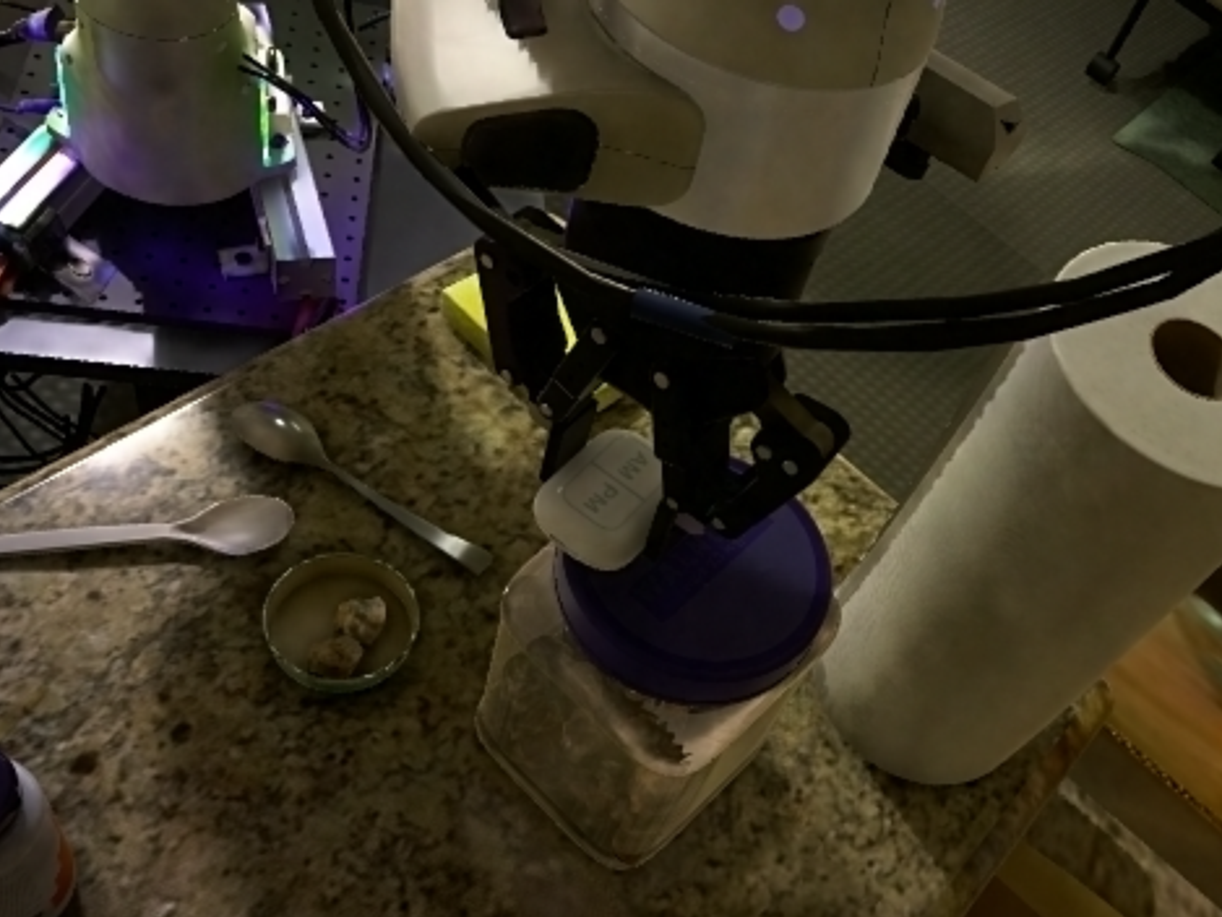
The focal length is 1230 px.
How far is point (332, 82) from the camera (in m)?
1.180
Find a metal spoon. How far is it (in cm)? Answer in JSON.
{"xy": [293, 431], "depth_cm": 67.3}
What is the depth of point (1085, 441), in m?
0.462
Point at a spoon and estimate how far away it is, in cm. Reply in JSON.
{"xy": [251, 522], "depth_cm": 64.5}
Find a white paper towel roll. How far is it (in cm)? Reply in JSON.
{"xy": [1043, 548], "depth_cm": 50.3}
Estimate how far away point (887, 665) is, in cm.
61.8
